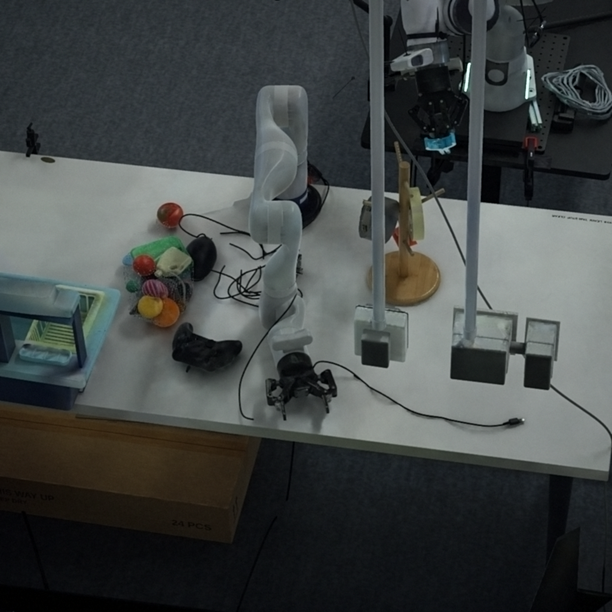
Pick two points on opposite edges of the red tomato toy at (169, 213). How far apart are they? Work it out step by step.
Physical size ≈ 5.9 cm
Opposite edges: (163, 225), (175, 203)
Apparent size = √((175 - 163)² + (225 - 203)²) = 25 px
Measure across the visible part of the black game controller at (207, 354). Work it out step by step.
Physical size ≈ 13.6 cm
Opposite edges: (172, 342), (230, 362)
Apparent size = √((230 - 172)² + (362 - 342)²) = 61 px
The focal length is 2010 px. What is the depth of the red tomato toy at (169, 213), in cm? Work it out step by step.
Distance from the camera = focal length × physical size / apparent size = 2010 × 5.9 / 25 = 474.4 cm
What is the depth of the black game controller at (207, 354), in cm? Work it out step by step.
Distance from the camera = focal length × physical size / apparent size = 2010 × 13.6 / 61 = 448.1 cm
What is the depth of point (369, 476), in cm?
509.6
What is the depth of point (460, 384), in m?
4.32
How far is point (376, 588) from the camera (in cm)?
485.5
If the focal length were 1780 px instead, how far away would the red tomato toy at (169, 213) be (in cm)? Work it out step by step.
Distance from the camera = focal length × physical size / apparent size = 1780 × 5.9 / 25 = 420.1 cm
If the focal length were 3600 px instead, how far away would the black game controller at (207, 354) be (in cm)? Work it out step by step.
Distance from the camera = focal length × physical size / apparent size = 3600 × 13.6 / 61 = 802.6 cm
